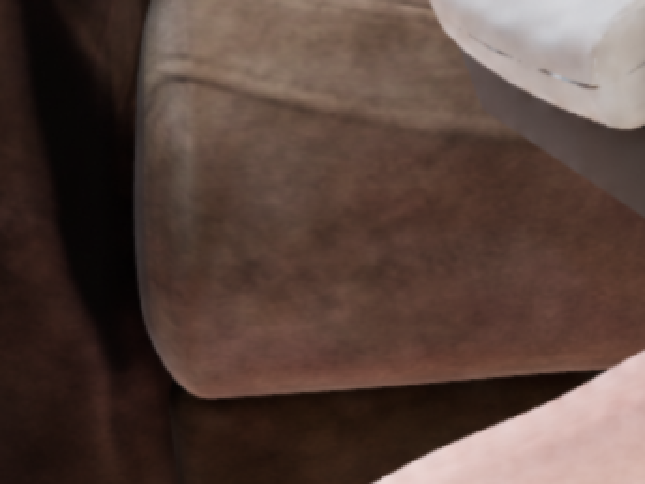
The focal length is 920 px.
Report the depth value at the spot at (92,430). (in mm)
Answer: ~421mm
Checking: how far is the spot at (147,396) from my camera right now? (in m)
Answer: ~0.42m
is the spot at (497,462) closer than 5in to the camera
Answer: Nope
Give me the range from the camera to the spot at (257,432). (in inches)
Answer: ~17in
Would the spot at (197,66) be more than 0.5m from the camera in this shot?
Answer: Nope
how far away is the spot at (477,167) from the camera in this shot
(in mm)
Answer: ~339mm
